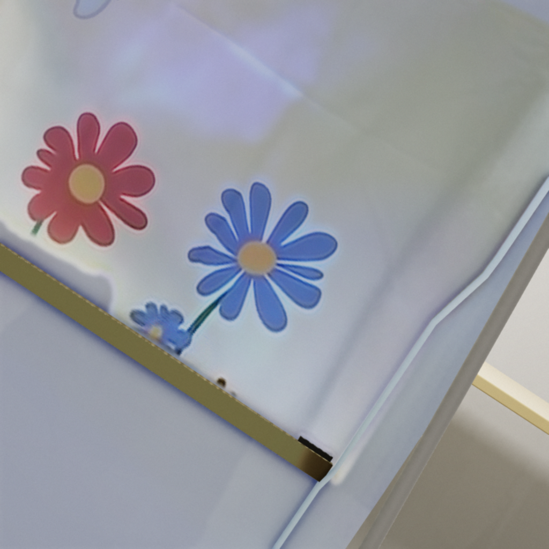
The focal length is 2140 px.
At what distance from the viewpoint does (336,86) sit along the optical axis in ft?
7.931

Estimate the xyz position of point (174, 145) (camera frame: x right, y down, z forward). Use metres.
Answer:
(-0.113, -0.146, 2.416)

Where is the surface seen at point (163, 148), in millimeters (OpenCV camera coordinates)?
(-125, -142, 2416)

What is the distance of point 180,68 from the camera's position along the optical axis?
2407mm

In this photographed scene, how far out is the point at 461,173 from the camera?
2419 mm

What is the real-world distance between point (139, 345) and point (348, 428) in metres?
0.254

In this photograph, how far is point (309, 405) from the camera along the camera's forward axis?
7.968ft

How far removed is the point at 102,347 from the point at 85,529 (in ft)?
0.686

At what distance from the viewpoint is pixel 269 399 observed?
2.430m

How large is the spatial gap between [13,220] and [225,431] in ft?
1.110

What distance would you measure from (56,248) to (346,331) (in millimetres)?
340

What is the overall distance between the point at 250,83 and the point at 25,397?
437 millimetres

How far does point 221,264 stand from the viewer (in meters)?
2.428

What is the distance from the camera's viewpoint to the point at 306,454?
2.420m

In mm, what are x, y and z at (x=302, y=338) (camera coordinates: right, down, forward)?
(31, 73, 2427)

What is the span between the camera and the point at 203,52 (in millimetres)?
2408

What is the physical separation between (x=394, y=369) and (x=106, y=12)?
0.516 metres

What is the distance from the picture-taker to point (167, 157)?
2.417m
